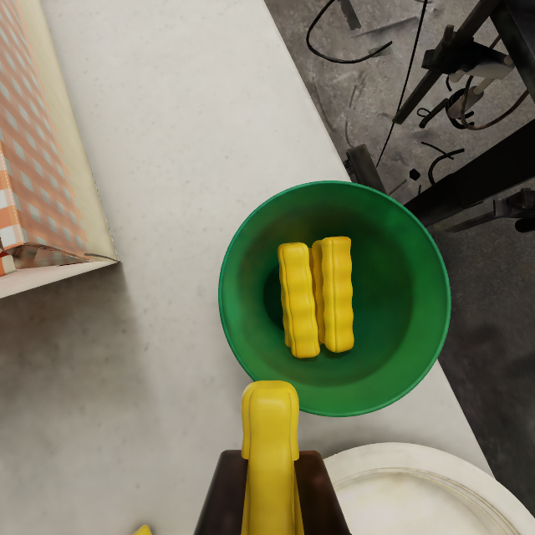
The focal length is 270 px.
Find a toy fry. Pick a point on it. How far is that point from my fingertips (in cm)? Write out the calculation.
Where the fingertips would meet: at (270, 497), depth: about 6.1 cm
Toy fry: at (298, 292), depth: about 12.0 cm
Ahead = object depth - fingertip depth = 12.0 - 6.1 = 5.9 cm
Right of the fingertips: about 1.3 cm
Down from the fingertips: about -4.1 cm
Straight-line distance = sqrt(ahead^2 + right^2 + down^2) = sqrt(5.9^2 + 1.3^2 + (-4.1)^2) = 7.3 cm
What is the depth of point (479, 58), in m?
0.34
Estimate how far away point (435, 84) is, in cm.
116.0
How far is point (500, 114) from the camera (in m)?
1.15
